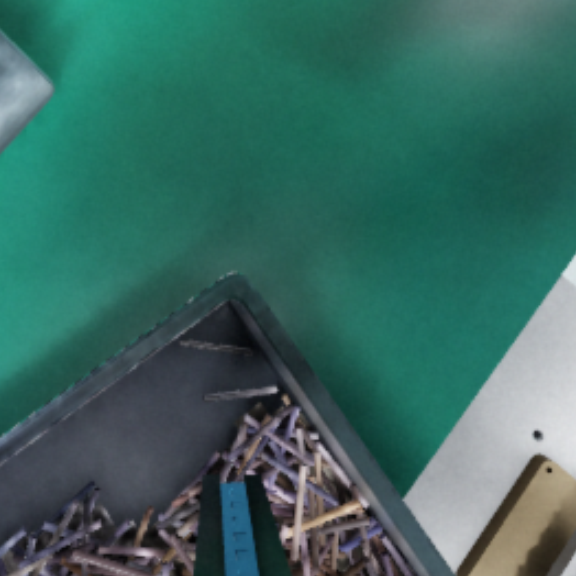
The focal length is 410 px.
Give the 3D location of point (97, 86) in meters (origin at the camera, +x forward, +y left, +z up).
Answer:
(0.129, 0.072, 0.079)

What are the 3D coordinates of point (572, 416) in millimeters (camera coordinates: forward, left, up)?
(615, -308, -108)

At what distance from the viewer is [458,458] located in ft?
1.952

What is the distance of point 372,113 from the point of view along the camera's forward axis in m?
0.152

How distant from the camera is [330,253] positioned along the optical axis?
0.514 ft

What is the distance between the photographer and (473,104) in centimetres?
15.9

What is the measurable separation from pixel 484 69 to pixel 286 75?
7.6 centimetres

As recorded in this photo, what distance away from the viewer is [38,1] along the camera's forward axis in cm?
11.8

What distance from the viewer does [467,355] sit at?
0.172 meters

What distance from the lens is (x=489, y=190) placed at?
0.540 feet

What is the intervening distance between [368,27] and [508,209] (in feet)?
0.280

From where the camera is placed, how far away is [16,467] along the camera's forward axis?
144mm

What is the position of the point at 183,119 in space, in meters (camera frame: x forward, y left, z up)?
(0.138, 0.040, 0.067)

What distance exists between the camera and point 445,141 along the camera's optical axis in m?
0.159
